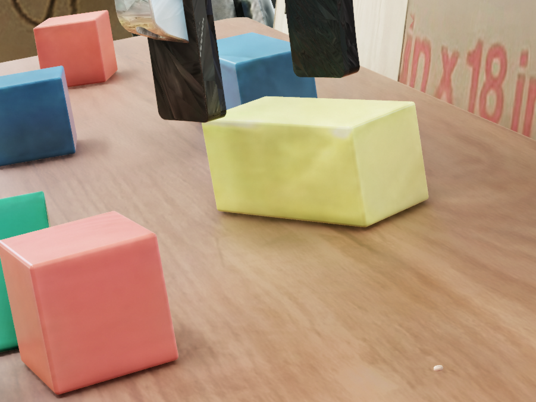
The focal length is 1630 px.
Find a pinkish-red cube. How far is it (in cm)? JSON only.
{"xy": [82, 332], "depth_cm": 35.7}
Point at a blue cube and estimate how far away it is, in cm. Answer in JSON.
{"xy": [40, 126], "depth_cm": 59.9}
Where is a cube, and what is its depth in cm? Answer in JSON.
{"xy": [53, 37], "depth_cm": 74.3}
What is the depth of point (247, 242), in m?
0.452
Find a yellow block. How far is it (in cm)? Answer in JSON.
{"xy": [328, 144], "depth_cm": 44.6}
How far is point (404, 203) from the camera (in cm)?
45.6
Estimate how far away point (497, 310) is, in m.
0.367
